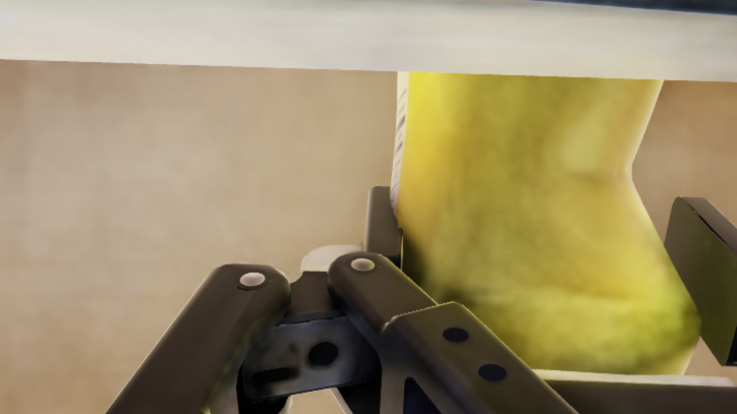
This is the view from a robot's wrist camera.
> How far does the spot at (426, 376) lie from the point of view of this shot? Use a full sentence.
The camera is separated from the spot at (426, 376) by 90mm.
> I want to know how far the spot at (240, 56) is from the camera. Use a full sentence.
The scene depth at the spot at (240, 56) is 72mm.
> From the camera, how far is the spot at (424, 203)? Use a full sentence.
From the lens, the spot at (424, 203) is about 135mm away.
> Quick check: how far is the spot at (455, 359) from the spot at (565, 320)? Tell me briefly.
Straight-line distance, the spot at (455, 359) to the spot at (565, 320): 38mm.
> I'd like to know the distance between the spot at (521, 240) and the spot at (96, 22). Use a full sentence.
The spot at (96, 22) lies at a distance from the spot at (521, 240) of about 84mm.
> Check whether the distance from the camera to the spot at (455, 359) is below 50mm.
no
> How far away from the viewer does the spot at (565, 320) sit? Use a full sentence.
In camera coordinates, the spot at (565, 320) has a depth of 119mm.
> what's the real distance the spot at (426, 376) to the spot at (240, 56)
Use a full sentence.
The distance separating the spot at (426, 376) and the spot at (240, 56) is roughly 46mm.
